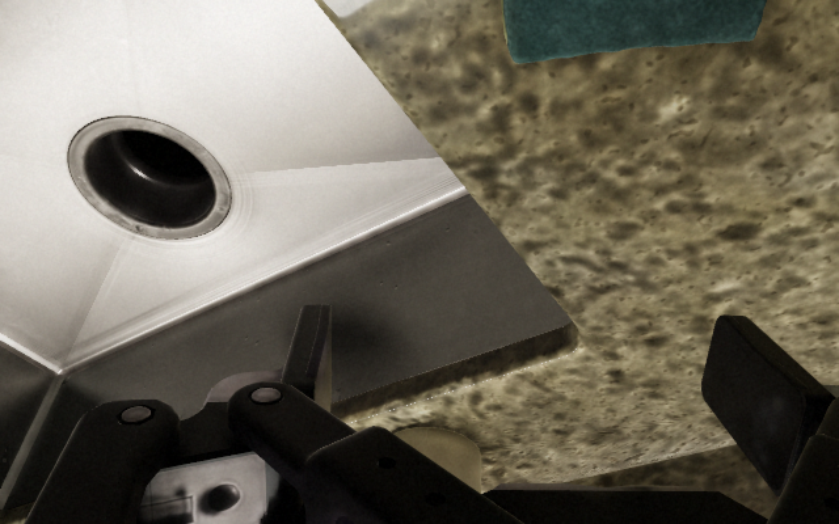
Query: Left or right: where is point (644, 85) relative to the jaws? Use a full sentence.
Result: Horizontally, point (644, 85) is offset from the gripper to the right.
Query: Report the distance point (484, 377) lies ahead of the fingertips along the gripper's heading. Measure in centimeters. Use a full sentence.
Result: The approach-axis offset between the TCP and point (484, 377) is 16 centimeters.
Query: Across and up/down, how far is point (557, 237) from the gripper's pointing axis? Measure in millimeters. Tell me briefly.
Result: Move the gripper 38 millimeters right and 17 millimeters down.
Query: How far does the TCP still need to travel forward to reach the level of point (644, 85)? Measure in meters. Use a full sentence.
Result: Moving straight along its axis, the tool tip reaches the level of point (644, 85) after 0.08 meters.
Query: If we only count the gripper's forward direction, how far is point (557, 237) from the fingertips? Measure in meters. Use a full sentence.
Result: In the pointing direction, the distance still to close between the jaws and point (557, 237) is 0.11 meters.
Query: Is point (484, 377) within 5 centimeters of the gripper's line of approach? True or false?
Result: false
